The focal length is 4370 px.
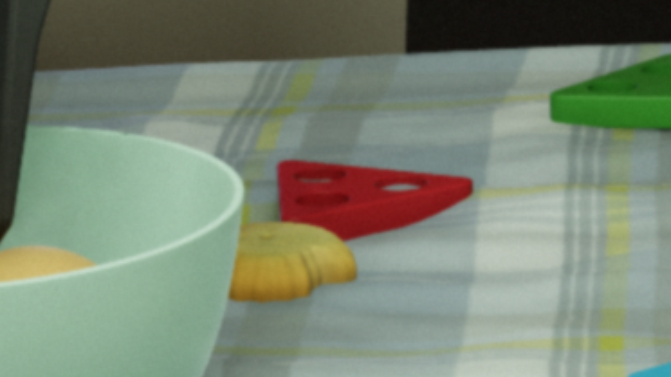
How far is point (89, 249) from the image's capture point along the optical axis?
899 mm

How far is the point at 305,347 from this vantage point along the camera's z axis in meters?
0.937

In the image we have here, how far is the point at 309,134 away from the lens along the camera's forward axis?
111.3 cm

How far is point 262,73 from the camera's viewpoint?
3.848 feet

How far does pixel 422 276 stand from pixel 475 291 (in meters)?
0.023

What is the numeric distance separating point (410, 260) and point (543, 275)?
0.032 meters

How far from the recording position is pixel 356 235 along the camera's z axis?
101.8cm

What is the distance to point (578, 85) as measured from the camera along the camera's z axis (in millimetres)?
1118

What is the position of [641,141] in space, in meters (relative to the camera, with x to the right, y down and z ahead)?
(0.077, -0.012, 1.096)

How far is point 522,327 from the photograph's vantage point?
0.943m

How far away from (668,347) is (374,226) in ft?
0.378

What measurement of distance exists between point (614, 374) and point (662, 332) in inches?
1.36

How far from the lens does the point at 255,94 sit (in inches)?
45.72

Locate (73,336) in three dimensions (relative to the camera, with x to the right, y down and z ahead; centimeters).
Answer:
(-4.8, 2.7, 80.5)
